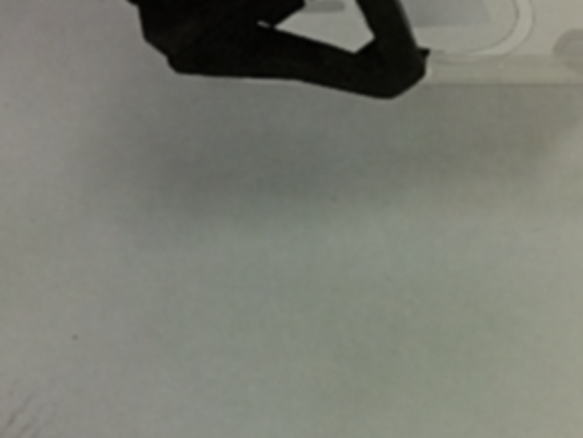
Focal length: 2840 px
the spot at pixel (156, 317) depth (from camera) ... 87.1cm.
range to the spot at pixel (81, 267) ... 88.4cm.
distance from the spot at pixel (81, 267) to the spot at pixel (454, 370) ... 12.0cm.
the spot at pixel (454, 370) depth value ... 86.9cm.
